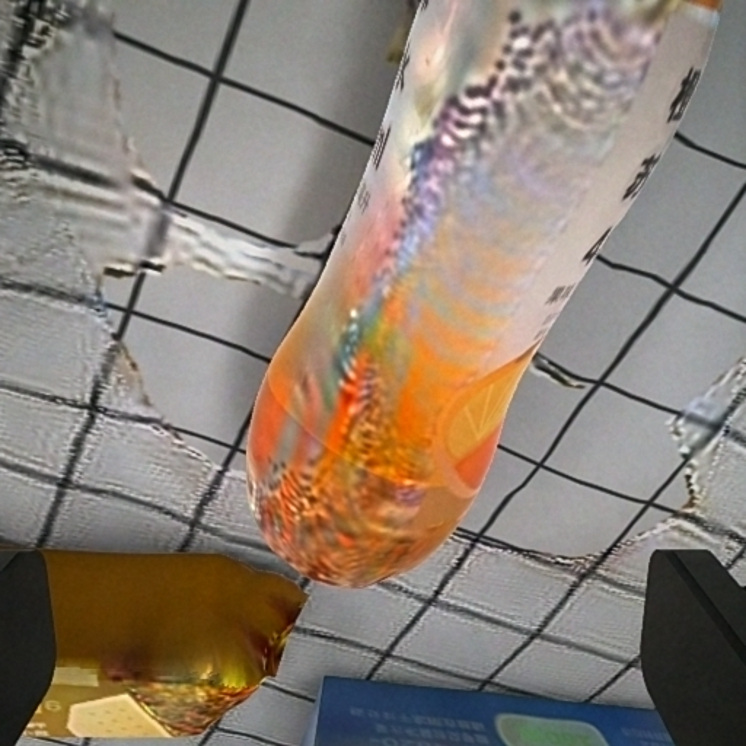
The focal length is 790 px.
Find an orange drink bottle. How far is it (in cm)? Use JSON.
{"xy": [474, 182], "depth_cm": 14.9}
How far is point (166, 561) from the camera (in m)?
0.281
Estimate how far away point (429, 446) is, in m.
0.187
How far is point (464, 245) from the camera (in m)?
0.157
